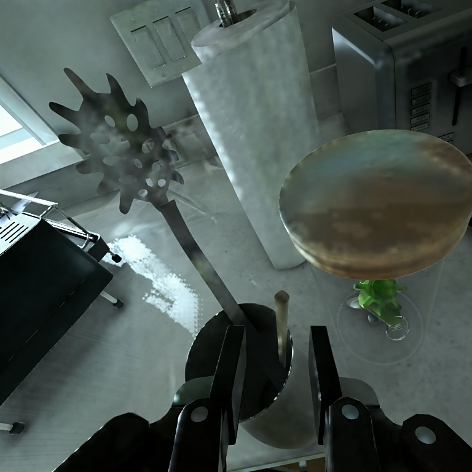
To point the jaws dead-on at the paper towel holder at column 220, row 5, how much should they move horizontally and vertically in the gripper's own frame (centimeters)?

left: 5.2 / up: 20.0

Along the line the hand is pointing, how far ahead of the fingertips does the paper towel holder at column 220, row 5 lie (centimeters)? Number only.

21.1

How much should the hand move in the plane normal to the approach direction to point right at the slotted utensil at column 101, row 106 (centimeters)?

left: 10.9 / up: 10.5

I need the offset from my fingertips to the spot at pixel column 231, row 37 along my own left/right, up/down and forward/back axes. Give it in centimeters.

left: 4.1 / up: 16.9 / forward: 19.1

